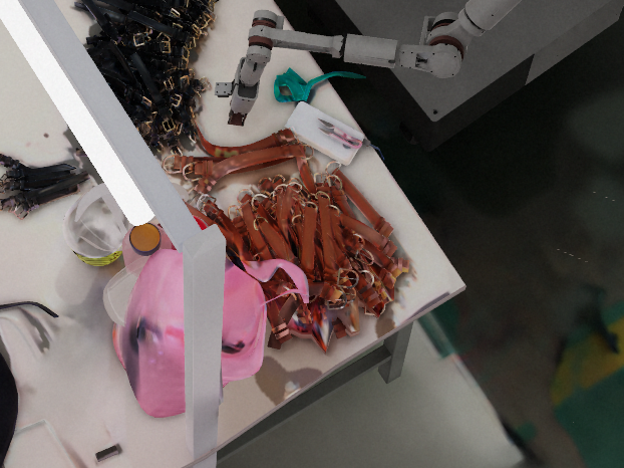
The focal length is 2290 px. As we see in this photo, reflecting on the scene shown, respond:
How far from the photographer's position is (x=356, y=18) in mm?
5119

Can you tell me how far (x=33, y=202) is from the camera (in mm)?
4558

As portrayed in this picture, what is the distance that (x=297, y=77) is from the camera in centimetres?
466.0

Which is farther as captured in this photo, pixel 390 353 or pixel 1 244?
pixel 390 353

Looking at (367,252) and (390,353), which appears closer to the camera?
(367,252)

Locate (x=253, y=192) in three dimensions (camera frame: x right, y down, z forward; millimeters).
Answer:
(-118, -84, 4594)

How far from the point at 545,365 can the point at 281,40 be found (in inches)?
52.82

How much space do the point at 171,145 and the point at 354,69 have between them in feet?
3.327

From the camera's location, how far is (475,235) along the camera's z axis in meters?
5.392

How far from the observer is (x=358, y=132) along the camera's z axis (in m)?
4.608

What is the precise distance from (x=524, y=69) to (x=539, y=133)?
0.344m

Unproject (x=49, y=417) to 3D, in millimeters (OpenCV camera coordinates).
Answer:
(-511, 357, 4445)

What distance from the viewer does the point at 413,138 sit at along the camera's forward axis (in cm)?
534.5

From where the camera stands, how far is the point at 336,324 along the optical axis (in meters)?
4.463

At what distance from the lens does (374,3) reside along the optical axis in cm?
513.1

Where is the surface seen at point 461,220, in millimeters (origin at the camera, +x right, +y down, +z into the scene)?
(353, -32, 5402)

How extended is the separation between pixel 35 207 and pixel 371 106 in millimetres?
1184

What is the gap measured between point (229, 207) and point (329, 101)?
0.314 metres

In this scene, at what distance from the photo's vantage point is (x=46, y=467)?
4.409 m

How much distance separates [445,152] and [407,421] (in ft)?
2.173
